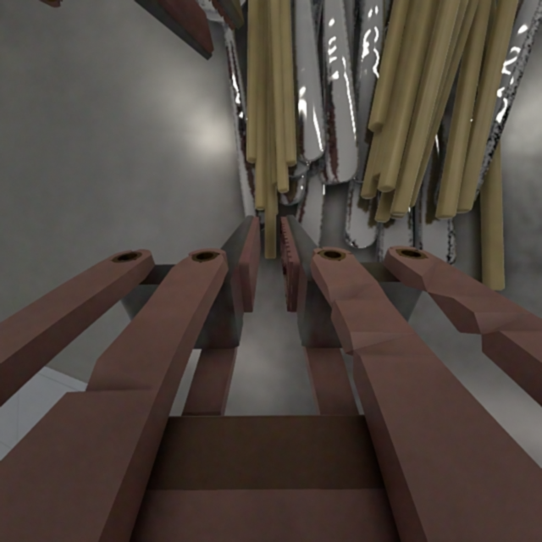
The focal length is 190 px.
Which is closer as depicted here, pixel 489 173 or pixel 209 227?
pixel 489 173

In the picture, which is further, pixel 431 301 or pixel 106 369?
pixel 431 301

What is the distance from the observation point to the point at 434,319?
0.102 metres

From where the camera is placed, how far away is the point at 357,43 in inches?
4.23

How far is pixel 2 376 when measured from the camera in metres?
0.020

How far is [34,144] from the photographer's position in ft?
0.613

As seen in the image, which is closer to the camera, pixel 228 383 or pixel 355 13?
pixel 228 383

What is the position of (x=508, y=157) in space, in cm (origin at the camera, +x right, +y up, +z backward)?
(11.7, 5.6, -9.2)

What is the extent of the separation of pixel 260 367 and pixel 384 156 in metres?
0.141

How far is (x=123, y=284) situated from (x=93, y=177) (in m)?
0.202

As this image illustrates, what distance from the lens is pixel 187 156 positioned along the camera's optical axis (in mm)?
141

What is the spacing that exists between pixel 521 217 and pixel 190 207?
19.2 centimetres

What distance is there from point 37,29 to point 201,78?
20.1 cm

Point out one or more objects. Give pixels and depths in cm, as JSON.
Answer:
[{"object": "tan chopstick", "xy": [272, 206], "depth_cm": 11.2}, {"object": "silver utensil", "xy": [337, 104], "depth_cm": 9.6}]

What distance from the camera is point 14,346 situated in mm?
22

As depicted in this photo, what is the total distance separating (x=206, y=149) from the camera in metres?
0.136

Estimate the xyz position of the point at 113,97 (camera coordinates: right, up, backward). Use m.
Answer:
(-0.133, 0.146, -0.157)

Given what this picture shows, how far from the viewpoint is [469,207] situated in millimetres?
82
